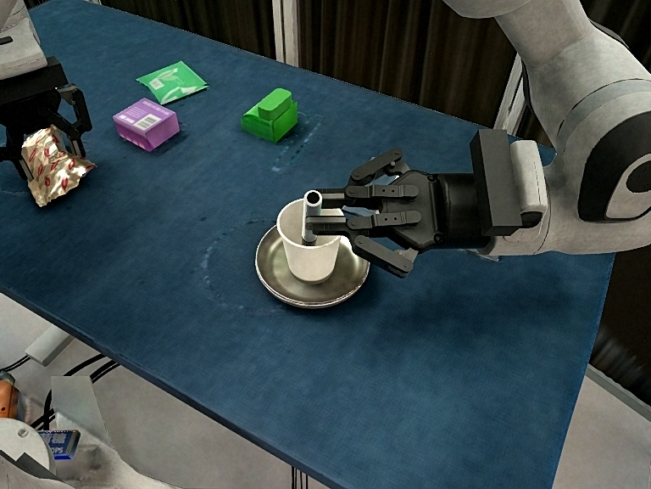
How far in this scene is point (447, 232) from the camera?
0.48 m

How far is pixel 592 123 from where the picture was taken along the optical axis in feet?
1.41

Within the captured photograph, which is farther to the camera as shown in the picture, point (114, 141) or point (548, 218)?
point (114, 141)

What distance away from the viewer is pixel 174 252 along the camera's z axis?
648 millimetres

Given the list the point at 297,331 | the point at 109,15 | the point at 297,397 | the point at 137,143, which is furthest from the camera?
the point at 109,15

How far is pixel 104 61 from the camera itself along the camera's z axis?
943 millimetres

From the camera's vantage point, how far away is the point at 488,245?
0.50m

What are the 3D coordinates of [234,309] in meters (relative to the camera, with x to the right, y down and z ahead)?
(-0.103, 0.074, 0.594)

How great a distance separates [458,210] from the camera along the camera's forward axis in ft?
1.56

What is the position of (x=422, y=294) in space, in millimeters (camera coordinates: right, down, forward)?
(114, 58, 615)

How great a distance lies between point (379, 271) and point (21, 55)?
18.06 inches

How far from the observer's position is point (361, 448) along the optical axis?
1.617ft

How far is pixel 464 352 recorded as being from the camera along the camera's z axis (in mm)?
564

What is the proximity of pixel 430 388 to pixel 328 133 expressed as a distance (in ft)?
1.44

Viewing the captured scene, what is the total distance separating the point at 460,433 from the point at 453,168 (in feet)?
1.31

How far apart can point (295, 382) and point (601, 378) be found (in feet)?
3.15
